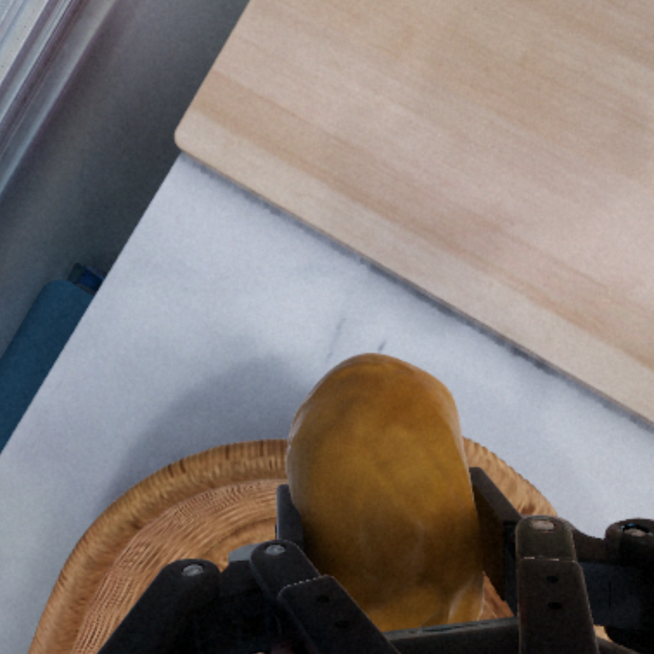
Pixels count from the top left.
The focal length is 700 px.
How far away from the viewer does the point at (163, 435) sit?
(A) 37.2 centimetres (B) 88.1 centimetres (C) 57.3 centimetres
(A) 37.2 centimetres

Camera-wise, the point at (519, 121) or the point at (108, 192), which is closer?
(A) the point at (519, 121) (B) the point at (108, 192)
(A) the point at (519, 121)

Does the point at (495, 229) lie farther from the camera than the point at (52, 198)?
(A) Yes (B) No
(B) No

